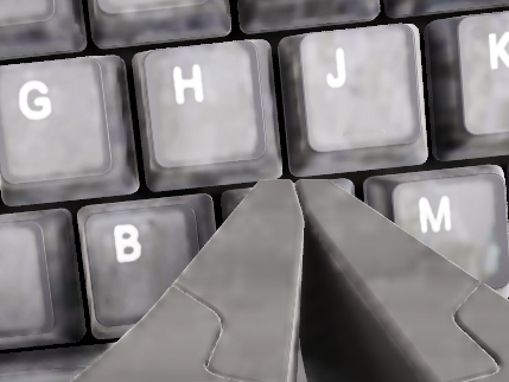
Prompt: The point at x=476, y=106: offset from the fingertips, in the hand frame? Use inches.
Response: right by 0.9 inches; up by 0.5 inches; forward by 0.2 inches

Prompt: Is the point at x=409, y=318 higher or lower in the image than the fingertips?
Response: lower

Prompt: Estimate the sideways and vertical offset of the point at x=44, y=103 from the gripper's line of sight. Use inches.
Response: left by 1.2 inches; up by 0.5 inches

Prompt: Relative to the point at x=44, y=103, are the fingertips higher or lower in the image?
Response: lower

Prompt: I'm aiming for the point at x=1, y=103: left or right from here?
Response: left

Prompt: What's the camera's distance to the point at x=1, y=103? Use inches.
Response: around 4.4 inches

